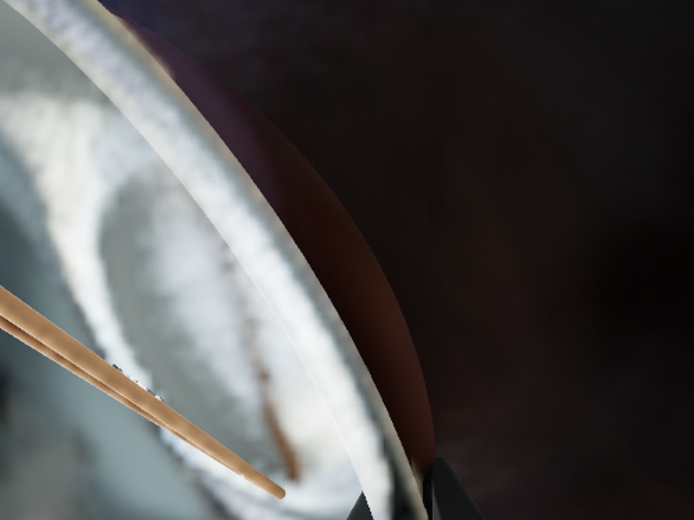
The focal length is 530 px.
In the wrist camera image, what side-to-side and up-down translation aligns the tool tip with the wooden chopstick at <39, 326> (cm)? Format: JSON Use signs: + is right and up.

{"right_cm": -10.1, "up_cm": 1.4}

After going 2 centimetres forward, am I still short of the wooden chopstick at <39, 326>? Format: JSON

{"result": true}

